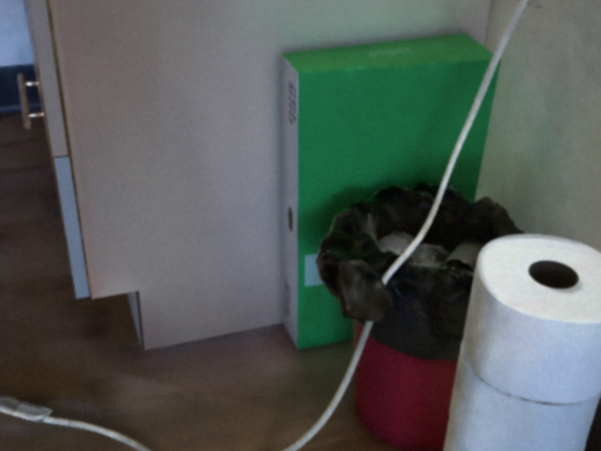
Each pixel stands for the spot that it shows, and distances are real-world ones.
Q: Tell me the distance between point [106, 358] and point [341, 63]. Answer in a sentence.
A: They're about 20.0 inches apart.
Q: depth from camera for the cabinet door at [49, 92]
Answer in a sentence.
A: It's about 34.6 inches away.
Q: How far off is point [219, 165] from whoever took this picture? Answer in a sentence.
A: That's 39.2 inches.
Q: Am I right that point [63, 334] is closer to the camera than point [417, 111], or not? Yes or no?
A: no
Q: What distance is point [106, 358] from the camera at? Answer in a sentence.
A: Its depth is about 42.9 inches.
